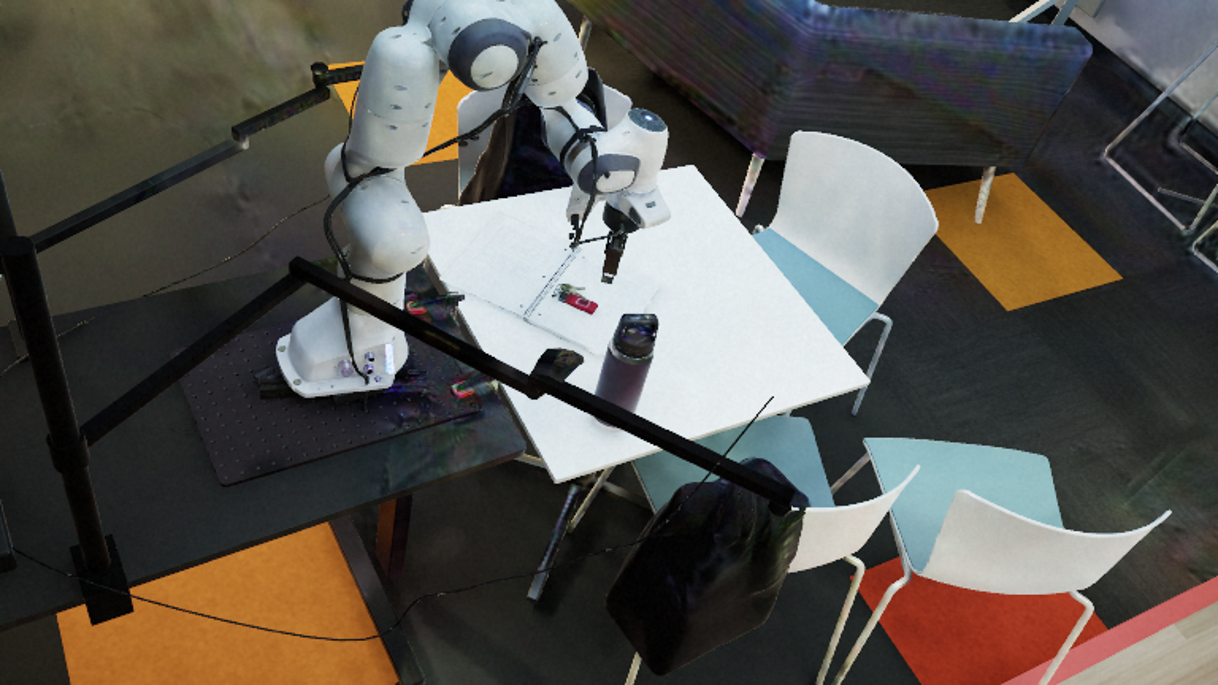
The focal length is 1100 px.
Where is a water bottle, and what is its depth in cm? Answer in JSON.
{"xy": [617, 375], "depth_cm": 200.3}
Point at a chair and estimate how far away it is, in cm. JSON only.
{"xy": [995, 508], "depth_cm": 210.6}
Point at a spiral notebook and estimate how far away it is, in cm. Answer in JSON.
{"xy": [506, 260], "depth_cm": 238.7}
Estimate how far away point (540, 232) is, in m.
2.472
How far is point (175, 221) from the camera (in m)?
3.299
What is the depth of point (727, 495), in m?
1.998
